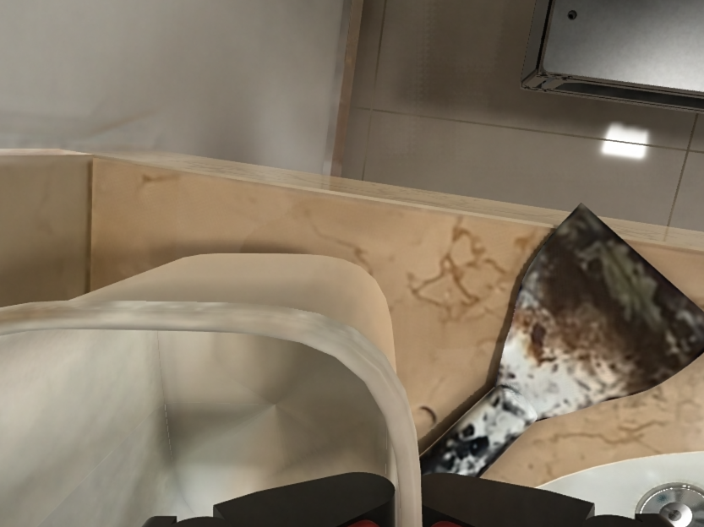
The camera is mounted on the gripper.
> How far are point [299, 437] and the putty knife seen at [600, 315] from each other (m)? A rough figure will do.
approximately 0.16 metres
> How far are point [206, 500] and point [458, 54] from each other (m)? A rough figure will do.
approximately 0.91 metres
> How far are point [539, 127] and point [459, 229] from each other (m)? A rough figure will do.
approximately 0.80 metres
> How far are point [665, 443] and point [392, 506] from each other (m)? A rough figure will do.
approximately 0.19 metres
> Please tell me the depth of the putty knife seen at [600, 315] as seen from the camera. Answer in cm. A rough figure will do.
approximately 26 centimetres
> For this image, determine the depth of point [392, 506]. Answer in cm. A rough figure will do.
approximately 17 centimetres
